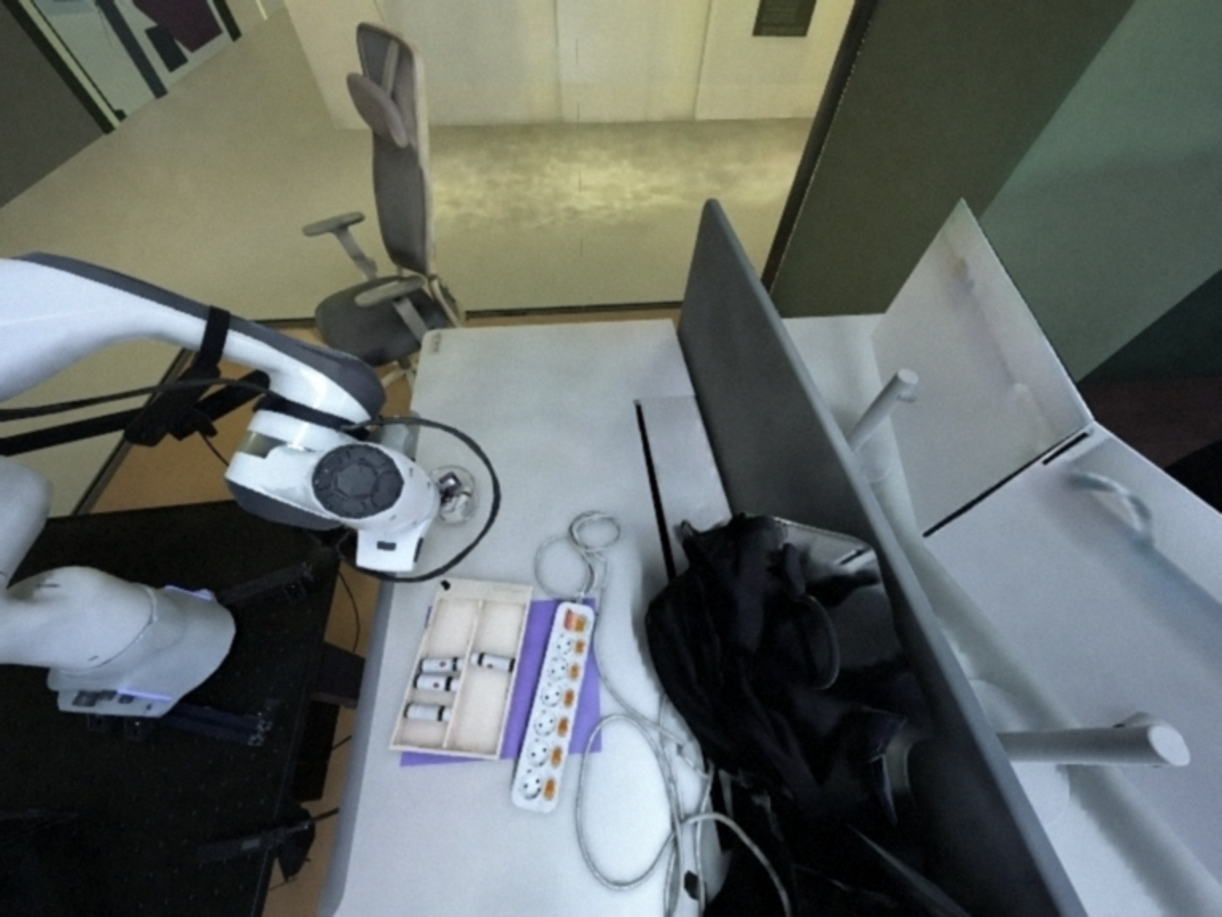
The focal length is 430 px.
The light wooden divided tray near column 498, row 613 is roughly 18.3 cm across.
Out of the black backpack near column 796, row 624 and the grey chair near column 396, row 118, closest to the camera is the black backpack.
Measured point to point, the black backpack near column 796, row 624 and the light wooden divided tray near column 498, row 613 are 56.7 cm apart.
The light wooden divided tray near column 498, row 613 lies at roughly 85.5 cm from the camera.
